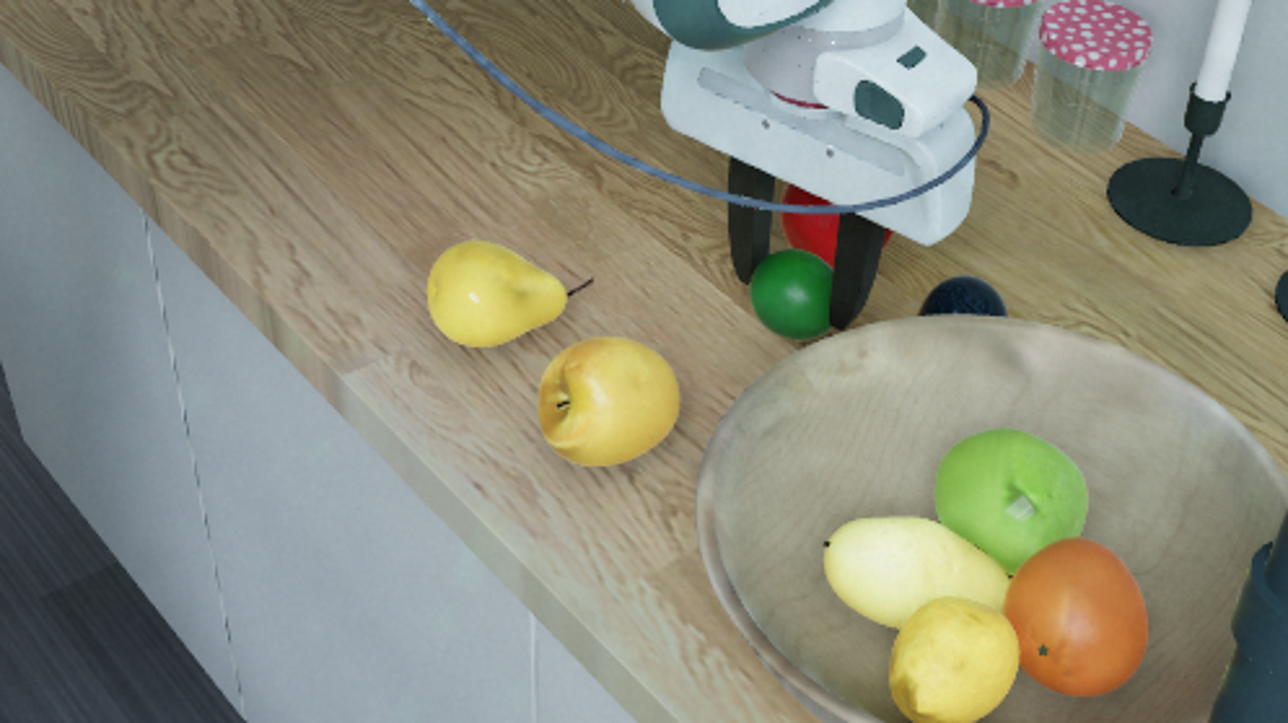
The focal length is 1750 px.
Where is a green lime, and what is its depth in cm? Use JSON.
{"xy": [778, 288], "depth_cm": 108.3}
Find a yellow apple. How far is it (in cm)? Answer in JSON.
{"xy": [579, 392], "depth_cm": 100.4}
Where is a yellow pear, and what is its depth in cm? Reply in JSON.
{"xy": [506, 299], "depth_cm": 108.8}
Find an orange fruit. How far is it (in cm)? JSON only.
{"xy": [1089, 599], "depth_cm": 89.0}
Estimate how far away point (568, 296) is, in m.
1.17
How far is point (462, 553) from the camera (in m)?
1.13
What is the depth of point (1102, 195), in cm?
132.7
